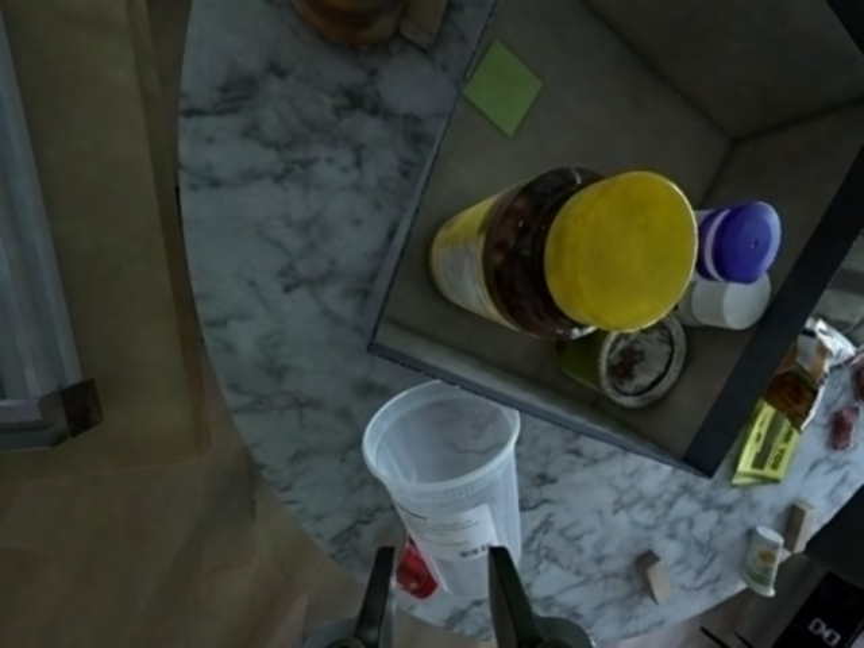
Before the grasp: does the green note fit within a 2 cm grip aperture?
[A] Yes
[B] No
[B]

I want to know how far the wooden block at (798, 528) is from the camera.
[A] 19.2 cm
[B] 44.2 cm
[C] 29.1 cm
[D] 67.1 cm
[B]

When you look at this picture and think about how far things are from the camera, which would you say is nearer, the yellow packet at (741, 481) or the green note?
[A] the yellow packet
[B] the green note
[B]

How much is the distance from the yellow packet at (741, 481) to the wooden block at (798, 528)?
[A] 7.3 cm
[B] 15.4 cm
[B]

